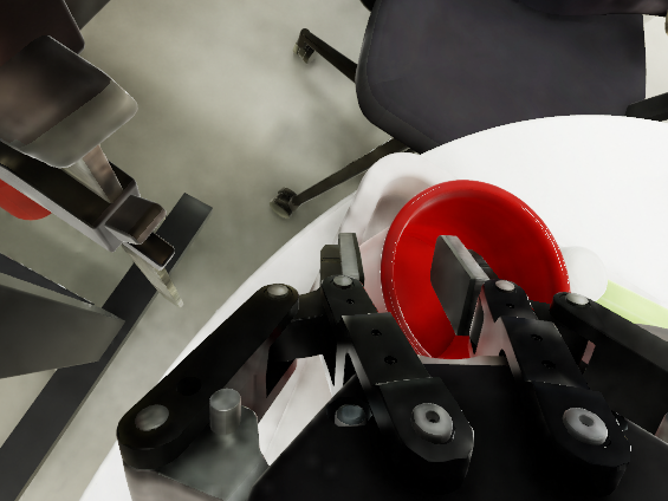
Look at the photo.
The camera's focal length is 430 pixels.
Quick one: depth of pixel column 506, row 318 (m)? About 0.10 m.
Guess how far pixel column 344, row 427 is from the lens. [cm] It's about 8 cm away.
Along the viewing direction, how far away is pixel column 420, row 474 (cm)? Estimated at 7 cm.
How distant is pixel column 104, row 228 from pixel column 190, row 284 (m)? Best guess: 0.84 m.
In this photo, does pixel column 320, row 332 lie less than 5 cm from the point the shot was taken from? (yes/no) no
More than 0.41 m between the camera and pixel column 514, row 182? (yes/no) no
